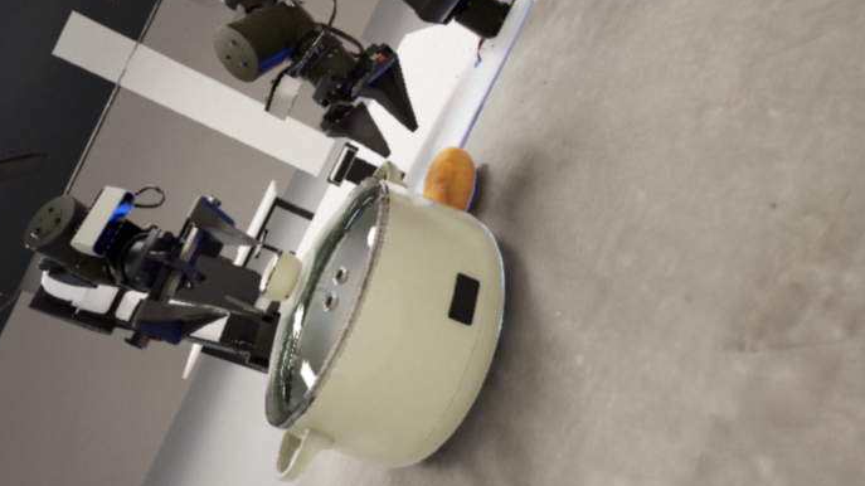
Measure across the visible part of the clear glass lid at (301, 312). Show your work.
Actual size ≈ 20.4 cm
Endpoints: (265, 403), (350, 192)
Size in pixels = √((350 - 265)² + (403 - 192)²) = 227 px
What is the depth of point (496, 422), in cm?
42.0
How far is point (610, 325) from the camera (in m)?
0.358
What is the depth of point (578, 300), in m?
0.397
